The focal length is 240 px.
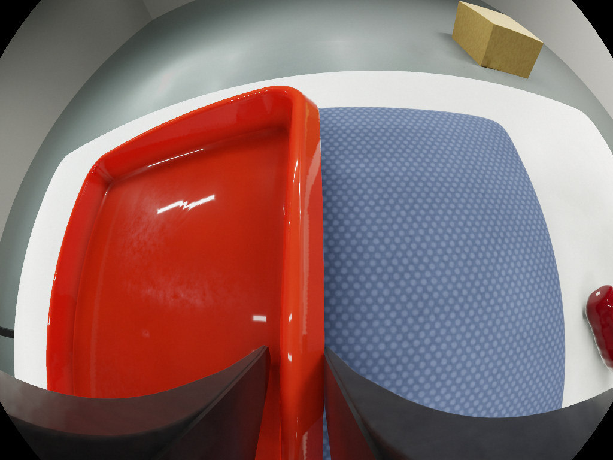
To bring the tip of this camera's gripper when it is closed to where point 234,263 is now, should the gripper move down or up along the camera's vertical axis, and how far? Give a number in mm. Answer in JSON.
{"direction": "up", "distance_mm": 36}

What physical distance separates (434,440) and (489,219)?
16.7 centimetres

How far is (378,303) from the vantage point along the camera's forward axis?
0.129 metres

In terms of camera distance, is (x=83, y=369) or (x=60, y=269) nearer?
(x=83, y=369)

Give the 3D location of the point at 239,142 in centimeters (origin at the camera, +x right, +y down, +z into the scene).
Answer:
(-5.0, -6.5, 16.7)

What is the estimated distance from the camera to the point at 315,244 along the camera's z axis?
10.1 centimetres

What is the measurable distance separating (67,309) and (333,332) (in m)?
0.246

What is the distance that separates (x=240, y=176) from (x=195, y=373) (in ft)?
0.407

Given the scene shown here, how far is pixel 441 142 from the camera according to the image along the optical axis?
0.167 metres

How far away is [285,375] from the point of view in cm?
7.5

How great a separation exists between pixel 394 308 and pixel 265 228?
0.086 metres

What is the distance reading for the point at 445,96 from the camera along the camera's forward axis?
23.8 centimetres

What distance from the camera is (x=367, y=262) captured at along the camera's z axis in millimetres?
139

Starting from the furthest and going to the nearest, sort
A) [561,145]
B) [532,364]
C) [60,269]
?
[561,145], [60,269], [532,364]

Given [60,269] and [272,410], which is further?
[60,269]

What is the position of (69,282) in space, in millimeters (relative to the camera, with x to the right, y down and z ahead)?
(-231, 51, 151)

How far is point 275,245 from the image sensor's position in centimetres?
12.6

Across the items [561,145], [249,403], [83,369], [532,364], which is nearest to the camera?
[249,403]

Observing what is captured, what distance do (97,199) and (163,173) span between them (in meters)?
0.106

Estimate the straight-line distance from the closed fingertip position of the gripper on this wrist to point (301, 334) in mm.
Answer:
25

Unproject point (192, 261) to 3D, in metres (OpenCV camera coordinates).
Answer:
(-0.070, 0.019, 0.136)

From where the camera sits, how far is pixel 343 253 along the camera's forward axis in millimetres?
144

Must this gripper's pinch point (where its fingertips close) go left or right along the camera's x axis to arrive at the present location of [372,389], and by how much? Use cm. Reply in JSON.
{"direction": "right", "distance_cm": 2.1}

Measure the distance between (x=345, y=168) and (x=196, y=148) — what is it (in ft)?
0.398

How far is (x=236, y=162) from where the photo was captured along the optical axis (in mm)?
159

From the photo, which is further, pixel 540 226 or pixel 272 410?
pixel 540 226

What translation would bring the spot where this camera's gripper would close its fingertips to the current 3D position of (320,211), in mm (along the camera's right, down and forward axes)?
(12, -63, 12)
